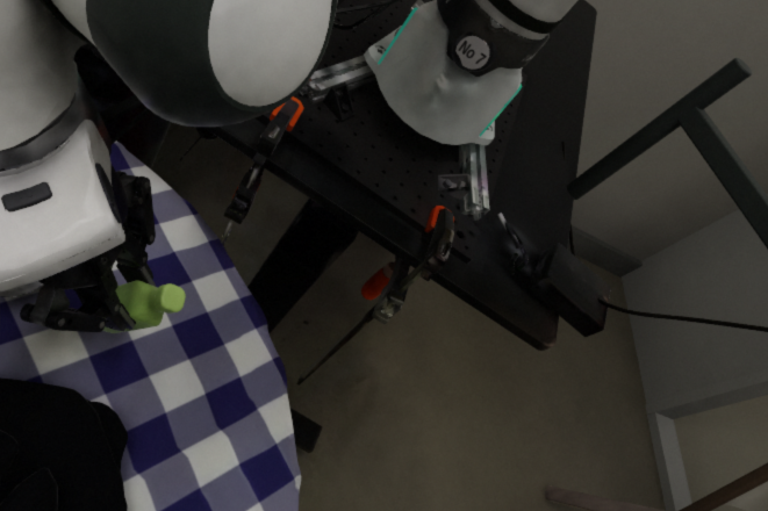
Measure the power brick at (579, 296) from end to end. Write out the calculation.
Real size: about 10.3 cm
Opposite edges: (538, 261), (606, 319)
Size in the image = sqrt((606 - 538)^2 + (319 - 261)^2) = 89 px
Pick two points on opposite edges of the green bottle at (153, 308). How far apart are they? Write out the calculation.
Real size: about 3.7 cm
Opposite edges: (148, 283), (157, 326)
Size in the image = sqrt((157 - 148)^2 + (326 - 283)^2) = 44 px
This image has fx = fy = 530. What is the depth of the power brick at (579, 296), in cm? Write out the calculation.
Distance from the camera = focal length * real size / size in the image = 530 * 10.3 / 89 = 61.3 cm
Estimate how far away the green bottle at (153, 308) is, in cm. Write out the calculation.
Distance from the camera = focal length * real size / size in the image = 530 * 3.7 / 44 = 44.6 cm
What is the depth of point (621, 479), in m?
1.806
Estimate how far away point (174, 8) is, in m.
0.173
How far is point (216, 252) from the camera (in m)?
0.631
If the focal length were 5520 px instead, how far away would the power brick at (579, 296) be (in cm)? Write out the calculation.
Distance from the camera = focal length * real size / size in the image = 5520 * 10.3 / 89 = 638.8 cm
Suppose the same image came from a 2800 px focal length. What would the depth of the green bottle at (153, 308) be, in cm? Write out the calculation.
Distance from the camera = focal length * real size / size in the image = 2800 * 3.7 / 44 = 235.5 cm
